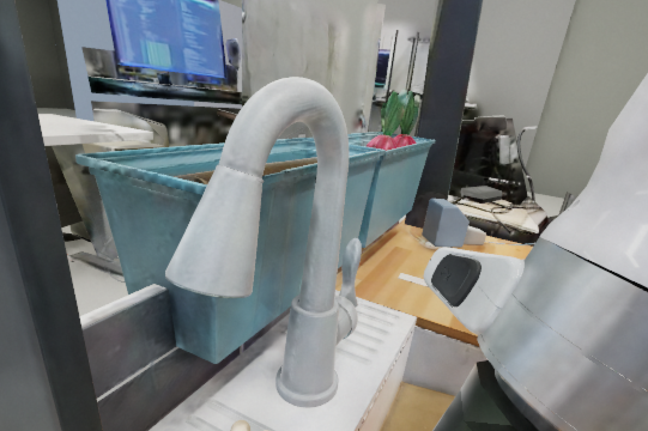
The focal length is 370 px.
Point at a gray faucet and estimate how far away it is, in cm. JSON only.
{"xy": [216, 232], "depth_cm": 15.4}
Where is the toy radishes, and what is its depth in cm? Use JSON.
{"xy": [393, 110], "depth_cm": 50.9}
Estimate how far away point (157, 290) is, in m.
0.23
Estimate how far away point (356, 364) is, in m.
0.33
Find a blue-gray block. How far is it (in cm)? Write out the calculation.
Pixel: (444, 222)
Opposite edges: (425, 219), (484, 232)
Size in pixels = sqrt((484 - 425)^2 + (232 - 219)^2) = 60 px
Physical size: about 11.0 cm
Distance from the camera = focal length * physical size / size in pixels = 370 * 11.0 / 60 = 67.8 cm
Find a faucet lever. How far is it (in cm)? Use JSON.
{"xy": [349, 255], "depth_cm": 30.1}
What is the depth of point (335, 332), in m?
0.28
